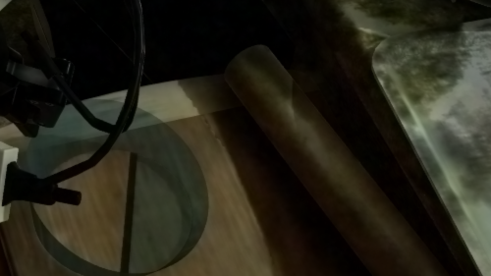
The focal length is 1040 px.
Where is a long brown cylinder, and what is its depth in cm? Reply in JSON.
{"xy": [401, 248], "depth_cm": 71.2}
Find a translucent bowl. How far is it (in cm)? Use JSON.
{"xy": [159, 220], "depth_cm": 77.1}
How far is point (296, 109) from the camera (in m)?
0.783
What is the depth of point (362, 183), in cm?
74.4
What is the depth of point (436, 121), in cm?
72.7
